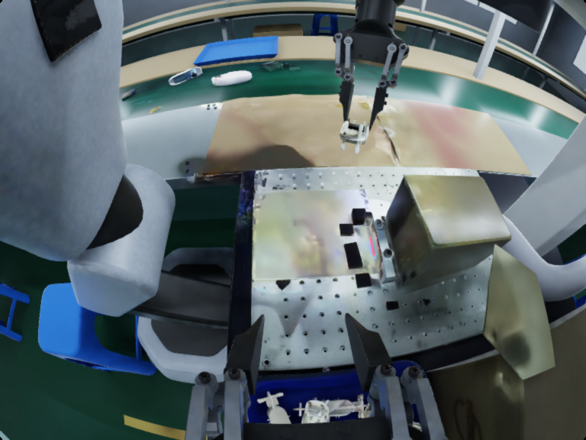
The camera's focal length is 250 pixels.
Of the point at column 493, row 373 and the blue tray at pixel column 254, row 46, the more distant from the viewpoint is the blue tray at pixel column 254, row 46.
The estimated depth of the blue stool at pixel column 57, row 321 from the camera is 525 mm.
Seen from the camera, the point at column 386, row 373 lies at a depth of 91 mm.
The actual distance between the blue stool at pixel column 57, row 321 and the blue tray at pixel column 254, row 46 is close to 1320 mm.
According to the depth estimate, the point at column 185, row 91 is 733 mm from the camera.
